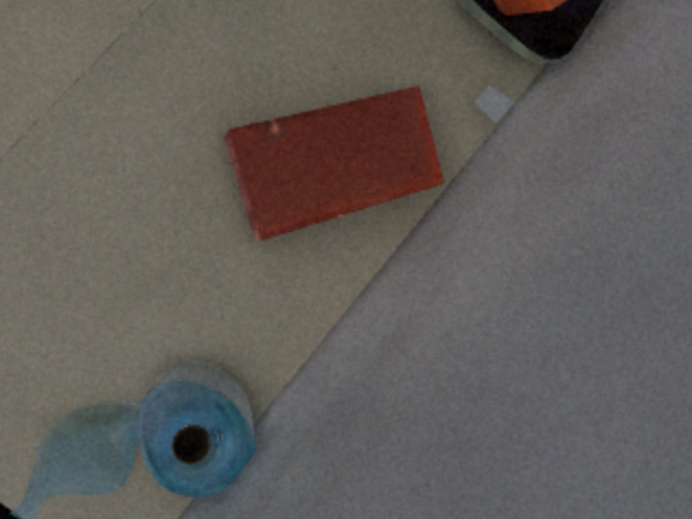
<question>From end to end, how long is the red rectangular block at (287, 163)? Answer in inches.</question>
<answer>9.2 inches</answer>
<question>Not the length, the width: how wide is the red rectangular block at (287, 163)? Answer in inches.</question>
<answer>4.8 inches</answer>
<question>What's the distance between the red rectangular block at (287, 163) and the light blue plastic roll at (202, 401)? Answer in inches.</question>
<answer>10.7 inches</answer>
<question>the depth at the red rectangular block at (287, 163)? Answer in inches.</question>
<answer>29.7 inches</answer>
<question>What's the depth of the light blue plastic roll in this frame? Answer in inches.</question>
<answer>28.4 inches</answer>
